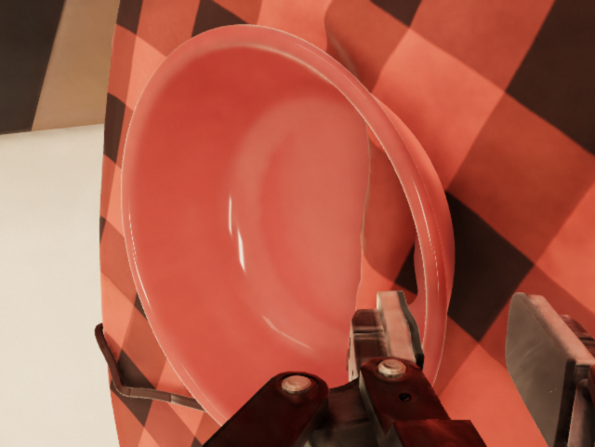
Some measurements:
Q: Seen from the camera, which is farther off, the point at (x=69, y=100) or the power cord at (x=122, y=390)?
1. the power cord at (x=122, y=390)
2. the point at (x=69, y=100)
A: 2.
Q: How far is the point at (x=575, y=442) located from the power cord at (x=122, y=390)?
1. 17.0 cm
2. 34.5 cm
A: 2.
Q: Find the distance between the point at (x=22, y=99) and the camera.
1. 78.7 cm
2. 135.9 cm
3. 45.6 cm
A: 1.
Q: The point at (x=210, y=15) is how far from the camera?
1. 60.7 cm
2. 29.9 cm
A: 2.
